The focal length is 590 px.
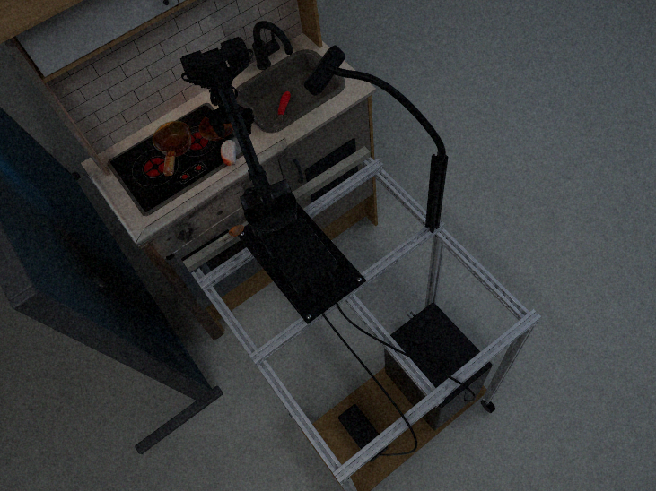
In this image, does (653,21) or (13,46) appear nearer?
(13,46)

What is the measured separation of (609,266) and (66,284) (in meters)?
1.525

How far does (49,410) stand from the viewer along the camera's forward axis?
5.787 ft

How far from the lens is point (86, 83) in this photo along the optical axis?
1236 mm

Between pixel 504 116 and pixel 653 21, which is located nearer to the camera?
pixel 504 116

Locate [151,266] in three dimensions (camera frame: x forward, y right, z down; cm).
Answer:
(196.7, -59.0, 7.0)

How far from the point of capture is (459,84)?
2.214m

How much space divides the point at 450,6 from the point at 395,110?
0.599 metres

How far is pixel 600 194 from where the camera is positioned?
1.928 m

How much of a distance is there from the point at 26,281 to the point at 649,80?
7.031 feet

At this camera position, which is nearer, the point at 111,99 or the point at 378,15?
the point at 111,99

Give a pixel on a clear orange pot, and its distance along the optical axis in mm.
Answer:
[170,146], 1365 mm

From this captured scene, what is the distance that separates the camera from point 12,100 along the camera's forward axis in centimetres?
240.8

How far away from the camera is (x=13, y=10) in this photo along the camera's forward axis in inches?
38.86

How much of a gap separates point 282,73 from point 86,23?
20.46 inches

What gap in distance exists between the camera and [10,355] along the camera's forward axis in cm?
186.4

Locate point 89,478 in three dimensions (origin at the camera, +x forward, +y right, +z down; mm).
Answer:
(1658, -669, 655)

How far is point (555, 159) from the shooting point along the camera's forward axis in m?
2.010
